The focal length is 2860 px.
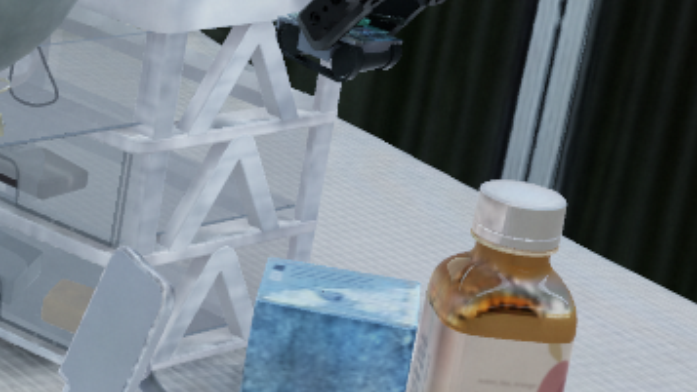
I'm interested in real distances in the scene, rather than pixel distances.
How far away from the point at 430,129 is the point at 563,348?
3.486 ft

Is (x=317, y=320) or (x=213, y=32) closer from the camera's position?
(x=317, y=320)

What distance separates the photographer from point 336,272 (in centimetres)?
146.6

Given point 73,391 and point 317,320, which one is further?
point 317,320

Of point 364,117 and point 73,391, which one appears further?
point 364,117

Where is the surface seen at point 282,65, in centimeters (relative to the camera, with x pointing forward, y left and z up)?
(146.0, 3.4, 6.7)

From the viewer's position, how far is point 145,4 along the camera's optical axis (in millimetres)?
1381

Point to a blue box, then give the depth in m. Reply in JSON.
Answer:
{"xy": [313, 320], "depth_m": 1.407}

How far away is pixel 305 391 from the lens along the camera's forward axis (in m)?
1.416

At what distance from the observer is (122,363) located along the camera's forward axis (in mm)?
1273

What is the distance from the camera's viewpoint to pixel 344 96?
89.65 inches

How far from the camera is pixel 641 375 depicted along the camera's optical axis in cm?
158.0

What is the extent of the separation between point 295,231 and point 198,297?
7.6 cm

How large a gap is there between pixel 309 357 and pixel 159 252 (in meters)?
0.094

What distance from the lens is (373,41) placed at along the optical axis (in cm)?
135.7

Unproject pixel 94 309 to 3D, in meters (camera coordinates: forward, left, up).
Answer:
(1.309, 0.115, -0.052)

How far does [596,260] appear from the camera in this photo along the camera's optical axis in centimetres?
178.0

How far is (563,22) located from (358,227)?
50.4 cm

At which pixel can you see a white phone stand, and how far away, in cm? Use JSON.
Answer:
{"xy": [122, 334], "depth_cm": 128.1}
